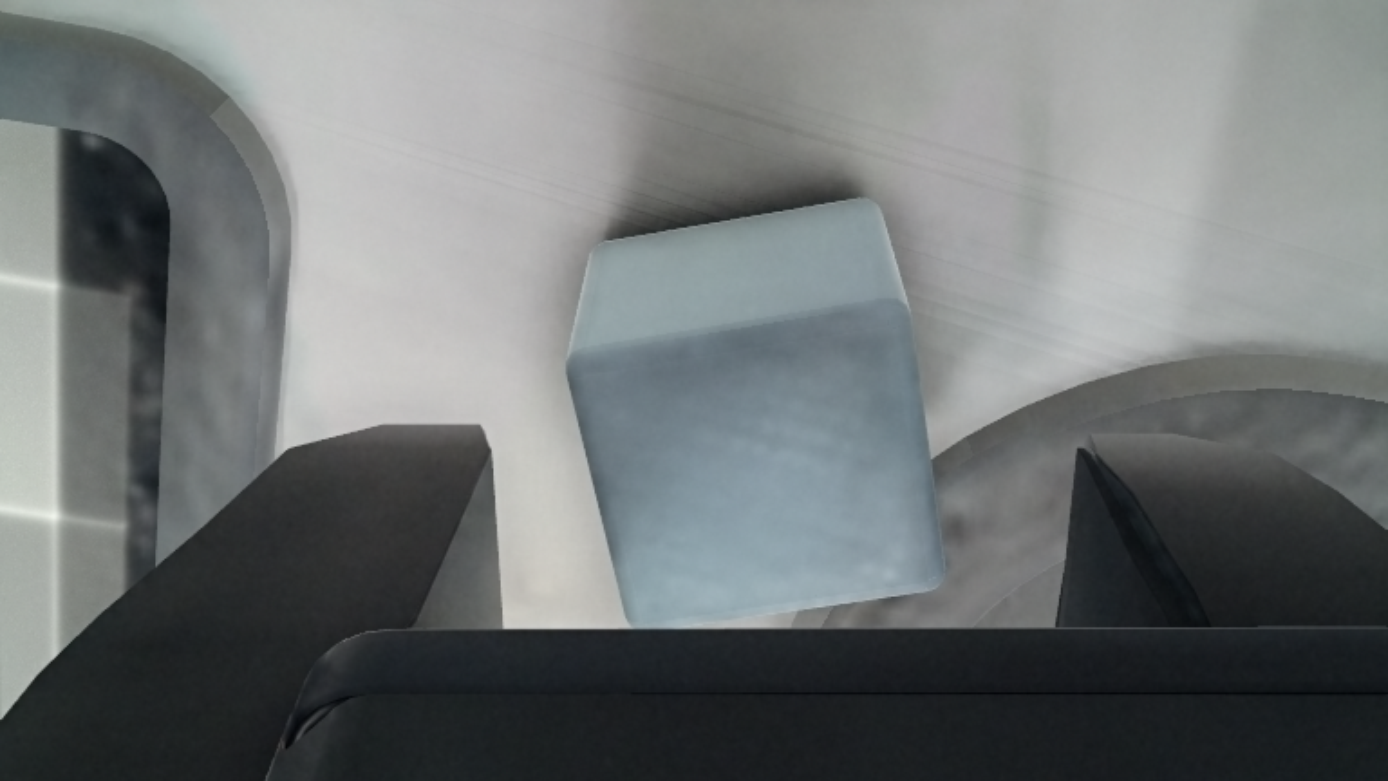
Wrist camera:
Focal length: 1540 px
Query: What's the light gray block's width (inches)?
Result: 0.9
